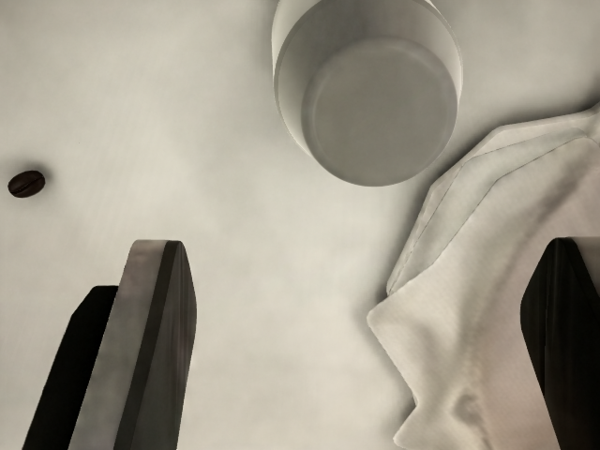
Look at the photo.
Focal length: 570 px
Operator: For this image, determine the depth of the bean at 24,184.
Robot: about 17.7 centimetres
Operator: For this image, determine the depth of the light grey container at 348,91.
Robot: about 9.7 centimetres
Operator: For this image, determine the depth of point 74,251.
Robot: about 19.7 centimetres
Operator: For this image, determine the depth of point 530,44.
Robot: about 16.2 centimetres
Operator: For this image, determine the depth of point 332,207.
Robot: about 18.8 centimetres
